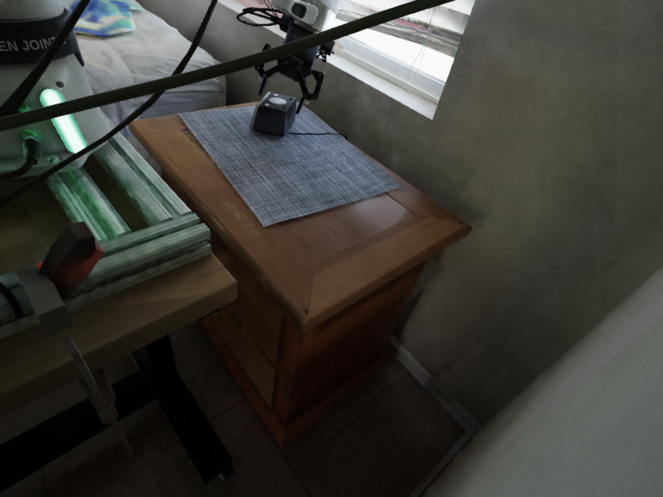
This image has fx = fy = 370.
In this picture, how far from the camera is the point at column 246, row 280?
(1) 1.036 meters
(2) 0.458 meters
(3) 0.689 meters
(3)
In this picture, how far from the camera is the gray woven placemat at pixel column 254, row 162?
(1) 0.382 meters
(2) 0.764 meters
(2)
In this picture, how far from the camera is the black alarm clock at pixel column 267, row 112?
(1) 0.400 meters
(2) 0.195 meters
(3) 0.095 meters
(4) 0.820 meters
(4)
